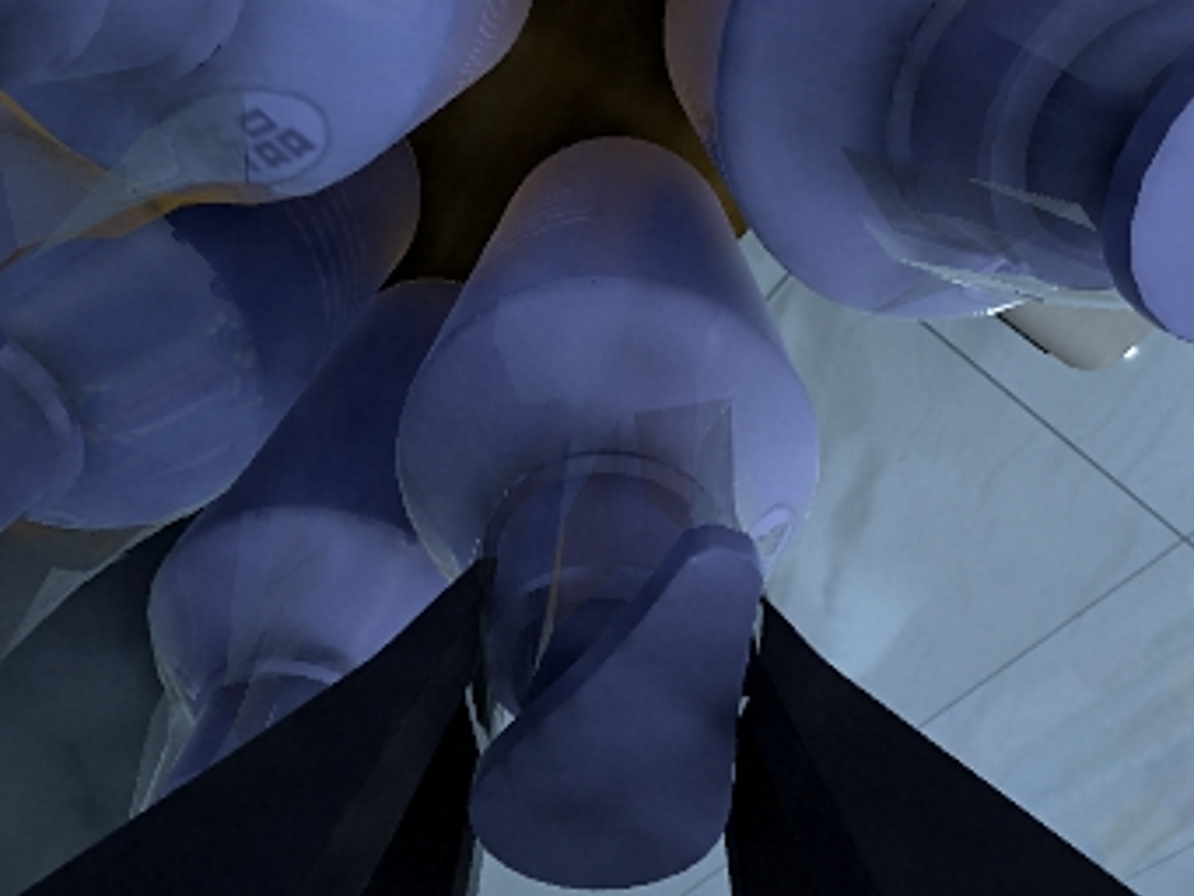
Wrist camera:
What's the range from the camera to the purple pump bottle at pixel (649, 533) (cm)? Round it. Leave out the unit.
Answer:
8
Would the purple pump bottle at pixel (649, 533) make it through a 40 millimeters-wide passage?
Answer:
No.
